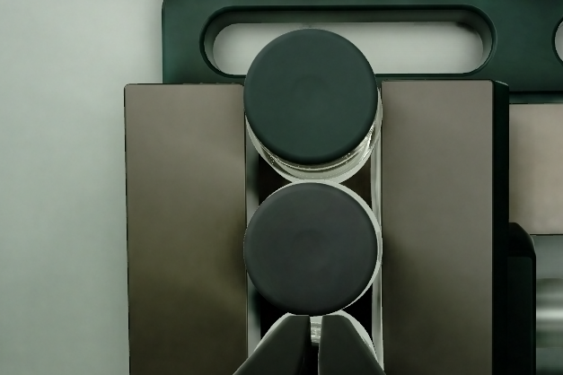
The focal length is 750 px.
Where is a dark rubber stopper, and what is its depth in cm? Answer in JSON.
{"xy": [295, 259], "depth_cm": 10.4}
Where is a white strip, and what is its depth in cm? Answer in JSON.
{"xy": [377, 309], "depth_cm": 11.9}
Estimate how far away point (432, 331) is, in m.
0.120
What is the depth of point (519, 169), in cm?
13.7
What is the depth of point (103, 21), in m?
0.162
